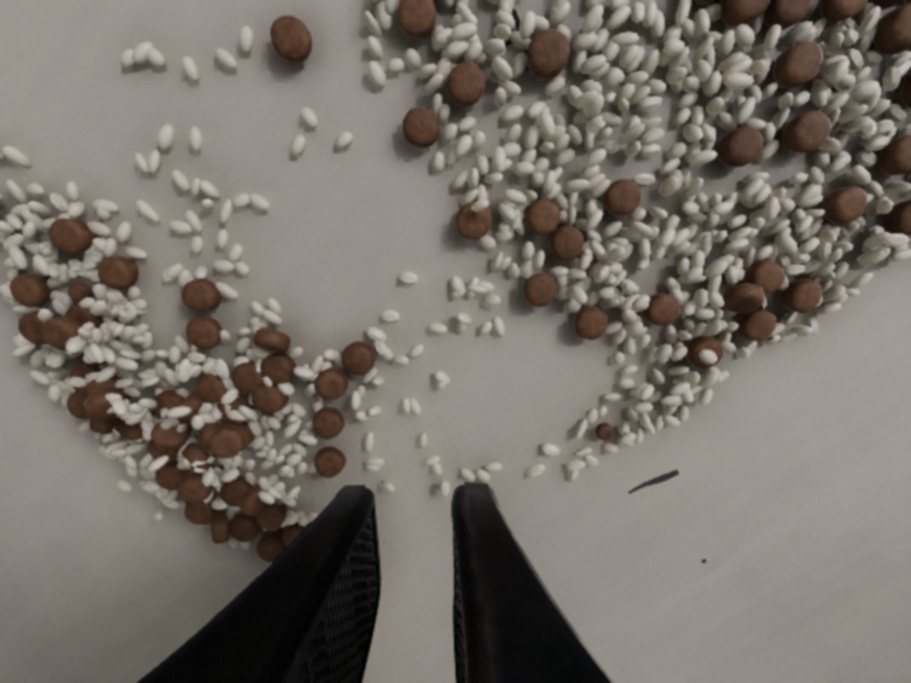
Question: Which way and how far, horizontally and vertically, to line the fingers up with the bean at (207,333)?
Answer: 5.0 cm to the left and 2.9 cm up

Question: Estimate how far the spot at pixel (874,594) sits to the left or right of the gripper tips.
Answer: 12.8 cm to the right

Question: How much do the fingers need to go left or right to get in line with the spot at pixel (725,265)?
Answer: 6.5 cm to the right

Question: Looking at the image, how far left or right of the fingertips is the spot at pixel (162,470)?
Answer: 6.6 cm to the left

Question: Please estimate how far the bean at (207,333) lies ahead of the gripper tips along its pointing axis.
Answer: 2.8 cm

